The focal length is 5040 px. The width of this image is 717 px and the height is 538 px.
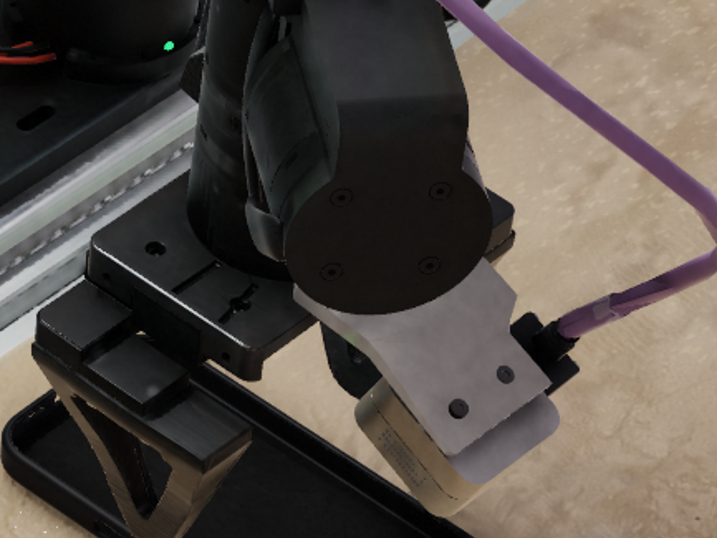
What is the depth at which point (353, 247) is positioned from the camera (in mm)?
1324

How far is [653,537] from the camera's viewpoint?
157.0 centimetres

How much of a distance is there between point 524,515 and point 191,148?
21.2cm

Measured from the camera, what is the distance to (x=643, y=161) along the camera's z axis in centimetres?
126.3

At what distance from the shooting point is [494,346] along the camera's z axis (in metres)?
1.42

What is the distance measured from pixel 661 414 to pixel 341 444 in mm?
106

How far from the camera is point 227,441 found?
1417mm

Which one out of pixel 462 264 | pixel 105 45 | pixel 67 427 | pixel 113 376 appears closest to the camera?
pixel 462 264

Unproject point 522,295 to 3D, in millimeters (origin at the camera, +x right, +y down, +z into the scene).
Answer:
(54, 9, 1646)

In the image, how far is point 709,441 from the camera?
1.60 m

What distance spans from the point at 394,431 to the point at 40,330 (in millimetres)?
106

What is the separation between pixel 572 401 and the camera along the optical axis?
161.2cm

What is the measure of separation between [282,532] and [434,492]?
0.476 ft

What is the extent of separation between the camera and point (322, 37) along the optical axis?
1.31 meters

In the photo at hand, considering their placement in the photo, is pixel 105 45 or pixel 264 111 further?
pixel 105 45

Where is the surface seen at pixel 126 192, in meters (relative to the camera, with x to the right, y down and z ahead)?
(-0.078, -0.026, 1.690)

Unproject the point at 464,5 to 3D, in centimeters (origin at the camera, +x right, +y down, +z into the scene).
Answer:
(2.6, -6.5, 123.6)

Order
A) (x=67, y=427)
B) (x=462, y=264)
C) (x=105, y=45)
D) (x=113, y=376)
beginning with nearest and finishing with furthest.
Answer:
1. (x=462, y=264)
2. (x=113, y=376)
3. (x=67, y=427)
4. (x=105, y=45)

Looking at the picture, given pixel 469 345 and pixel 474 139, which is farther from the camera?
pixel 474 139

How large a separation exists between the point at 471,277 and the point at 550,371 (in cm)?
3.6

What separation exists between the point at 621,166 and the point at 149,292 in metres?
0.32

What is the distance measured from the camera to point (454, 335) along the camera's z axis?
4.644 feet
